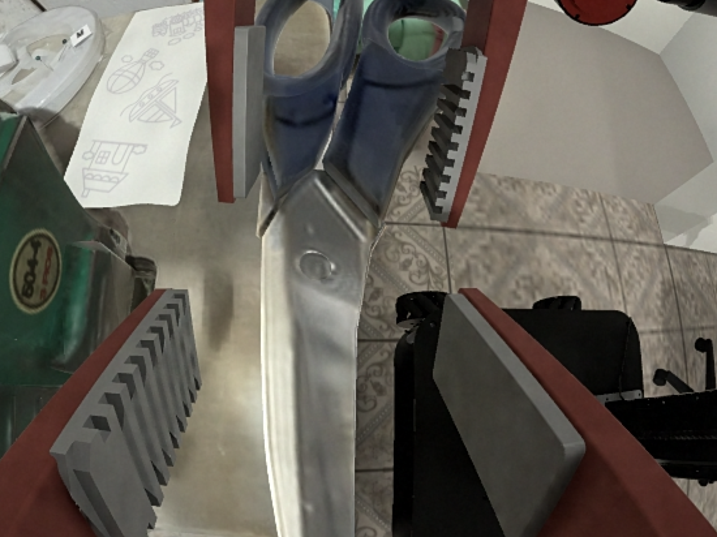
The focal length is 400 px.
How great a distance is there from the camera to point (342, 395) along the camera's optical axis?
81 millimetres

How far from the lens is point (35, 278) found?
11.1 cm

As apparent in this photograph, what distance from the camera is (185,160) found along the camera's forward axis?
0.744 ft

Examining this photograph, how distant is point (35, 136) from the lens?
0.11 metres

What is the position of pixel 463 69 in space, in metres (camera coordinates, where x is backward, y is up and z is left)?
(-0.075, 0.042, -0.023)

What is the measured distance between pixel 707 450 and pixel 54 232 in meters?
0.82

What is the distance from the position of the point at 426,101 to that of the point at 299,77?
37 millimetres

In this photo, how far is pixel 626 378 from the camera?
74.9 centimetres

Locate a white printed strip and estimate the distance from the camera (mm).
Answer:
(134, 106), 237 mm

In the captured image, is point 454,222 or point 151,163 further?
point 151,163

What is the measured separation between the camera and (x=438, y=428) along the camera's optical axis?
0.67 meters

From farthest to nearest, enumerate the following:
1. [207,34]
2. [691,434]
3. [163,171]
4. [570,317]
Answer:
1. [570,317]
2. [691,434]
3. [163,171]
4. [207,34]

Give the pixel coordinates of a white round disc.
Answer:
(80, 51)

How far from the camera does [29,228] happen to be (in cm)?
10.7

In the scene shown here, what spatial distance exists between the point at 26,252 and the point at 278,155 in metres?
0.10

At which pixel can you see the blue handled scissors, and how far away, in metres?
[325,269], 0.088 metres

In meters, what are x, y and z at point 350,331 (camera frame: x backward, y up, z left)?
(-0.086, -0.014, 0.002)

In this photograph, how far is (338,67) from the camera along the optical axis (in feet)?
0.36

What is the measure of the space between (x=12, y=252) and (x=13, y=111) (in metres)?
0.10

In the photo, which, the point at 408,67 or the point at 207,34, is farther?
the point at 408,67
